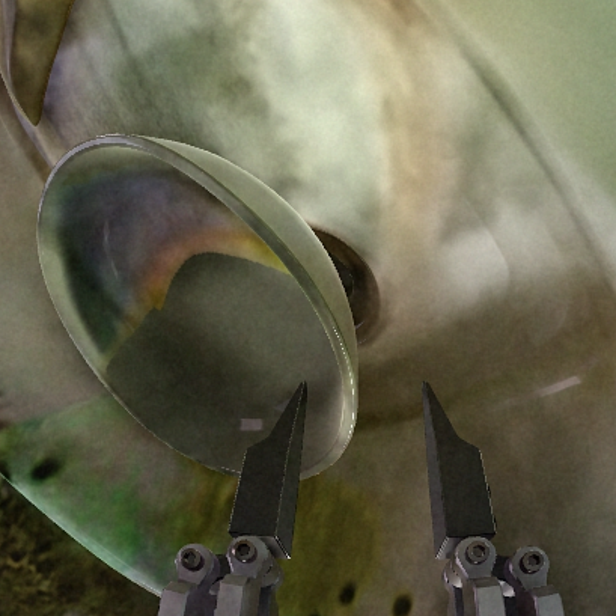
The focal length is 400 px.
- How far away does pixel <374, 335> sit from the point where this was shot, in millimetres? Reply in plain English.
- The camera is separated from pixel <374, 335> by 201 millimetres.
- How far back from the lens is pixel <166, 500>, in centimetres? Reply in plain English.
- The depth of pixel <166, 500> is 23.5 centimetres.
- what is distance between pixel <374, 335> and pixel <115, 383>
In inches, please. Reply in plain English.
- As the crow flies, pixel <374, 335> to pixel <115, 383> is 6.0 inches.
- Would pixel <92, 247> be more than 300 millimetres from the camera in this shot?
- No.
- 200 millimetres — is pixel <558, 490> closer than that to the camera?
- Yes.
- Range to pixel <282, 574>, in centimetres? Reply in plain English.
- Pixel <282, 574> is at a depth of 9.4 centimetres.
